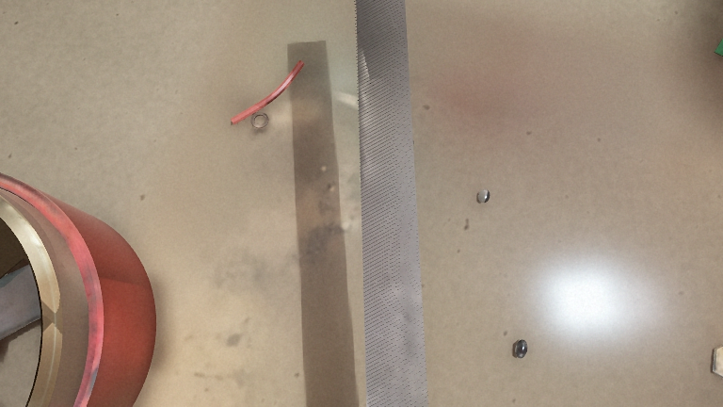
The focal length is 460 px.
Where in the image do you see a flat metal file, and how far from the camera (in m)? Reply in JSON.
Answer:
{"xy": [379, 80], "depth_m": 0.187}

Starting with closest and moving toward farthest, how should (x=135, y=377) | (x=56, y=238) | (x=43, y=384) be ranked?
(x=43, y=384), (x=56, y=238), (x=135, y=377)

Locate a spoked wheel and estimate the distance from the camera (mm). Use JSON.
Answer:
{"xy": [65, 301], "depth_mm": 169}

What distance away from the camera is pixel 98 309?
0.18 meters

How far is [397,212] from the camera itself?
18.1 centimetres

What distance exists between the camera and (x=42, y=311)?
0.536ft

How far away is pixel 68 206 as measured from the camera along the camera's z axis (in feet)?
0.70

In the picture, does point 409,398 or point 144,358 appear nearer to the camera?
point 409,398

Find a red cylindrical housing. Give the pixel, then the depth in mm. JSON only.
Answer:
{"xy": [120, 350], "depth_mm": 198}

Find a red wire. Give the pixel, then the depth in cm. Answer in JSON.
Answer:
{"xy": [287, 83], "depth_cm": 26.3}

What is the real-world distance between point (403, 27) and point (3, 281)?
0.626 ft

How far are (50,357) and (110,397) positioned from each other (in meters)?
0.05

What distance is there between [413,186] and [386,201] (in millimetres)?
12

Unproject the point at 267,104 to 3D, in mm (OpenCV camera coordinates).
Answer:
(-53, -56, 262)

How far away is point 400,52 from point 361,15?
22mm

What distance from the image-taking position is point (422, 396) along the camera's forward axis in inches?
6.79

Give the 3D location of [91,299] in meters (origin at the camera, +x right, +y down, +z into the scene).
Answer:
(-0.107, 0.038, 0.183)

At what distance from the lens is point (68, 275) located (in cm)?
17.6

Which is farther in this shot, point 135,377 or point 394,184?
point 135,377

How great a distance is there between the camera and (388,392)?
0.17m

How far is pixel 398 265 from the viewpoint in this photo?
0.585ft
